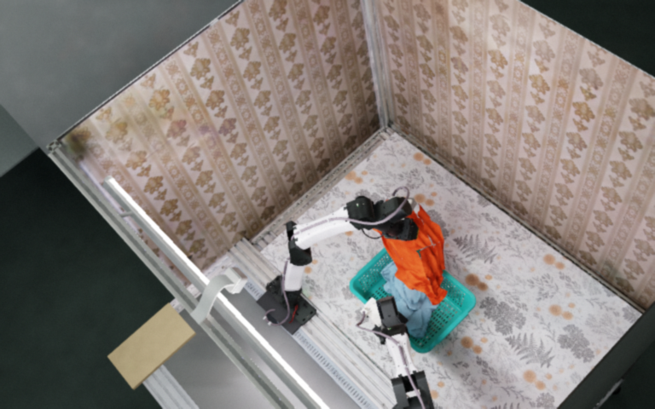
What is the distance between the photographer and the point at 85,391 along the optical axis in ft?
10.69

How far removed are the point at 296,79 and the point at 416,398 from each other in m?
1.05

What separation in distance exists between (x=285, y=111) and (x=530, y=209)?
89.5 centimetres

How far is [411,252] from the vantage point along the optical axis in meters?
2.21

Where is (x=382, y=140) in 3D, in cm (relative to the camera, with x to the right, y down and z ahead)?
(21.3, -24.9, 276.0)

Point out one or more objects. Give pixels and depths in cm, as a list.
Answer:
- teal plastic basket (468, 298): 227.3 cm

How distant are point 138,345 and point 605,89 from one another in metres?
1.70

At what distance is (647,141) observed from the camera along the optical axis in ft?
5.65

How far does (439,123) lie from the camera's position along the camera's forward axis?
2522 mm

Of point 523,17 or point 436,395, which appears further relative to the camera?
point 436,395

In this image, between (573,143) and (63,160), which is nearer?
(63,160)

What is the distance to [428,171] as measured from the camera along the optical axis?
2.63 m

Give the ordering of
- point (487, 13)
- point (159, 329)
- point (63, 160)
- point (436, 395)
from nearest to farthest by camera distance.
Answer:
point (63, 160), point (487, 13), point (436, 395), point (159, 329)

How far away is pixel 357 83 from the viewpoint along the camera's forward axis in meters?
2.53

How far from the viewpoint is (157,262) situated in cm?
153.5

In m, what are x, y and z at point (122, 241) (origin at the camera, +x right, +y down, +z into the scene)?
(-1.045, 0.189, 3.630)

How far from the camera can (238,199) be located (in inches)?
96.82

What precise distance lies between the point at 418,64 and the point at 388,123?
46.9 centimetres
